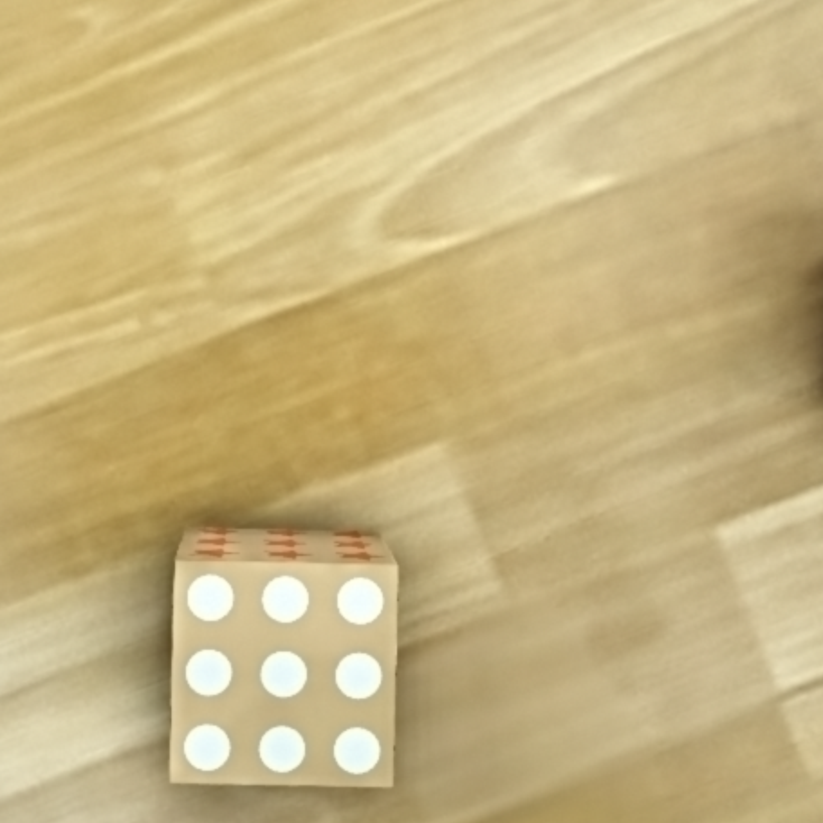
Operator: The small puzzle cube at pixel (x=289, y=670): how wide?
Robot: 29mm
